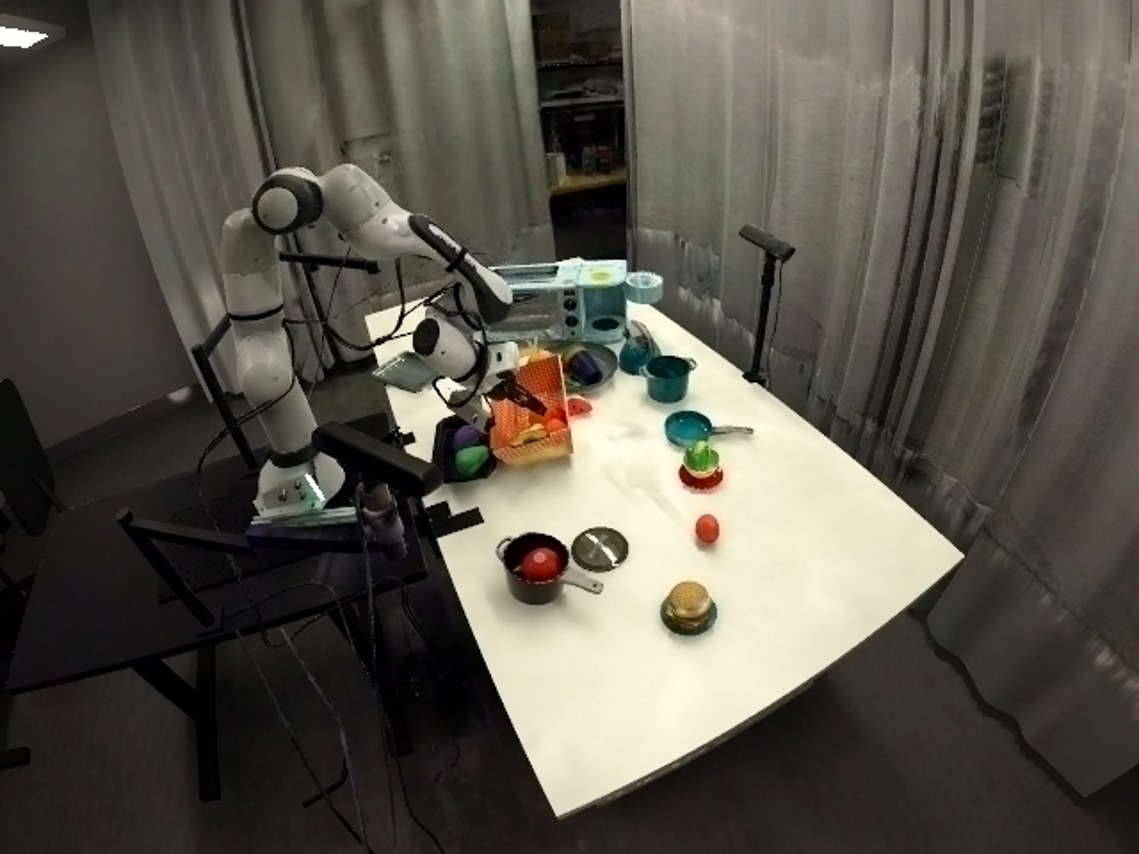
(1) What's the grasp width for the round pot lid @ (586, 554)? Tell me briefly.
Solution: roughly 10.8cm
(2) Of the round pot lid @ (586, 554) and the teal frying pan @ (678, 426), which is a longer way from the camera? Answer in a sentence.
Solution: The teal frying pan is the farther one.
(3) Say the depth of the black saucepan @ (545, 593). Answer in a sentence.
Solution: The black saucepan @ (545, 593) sits about 92.5cm away.
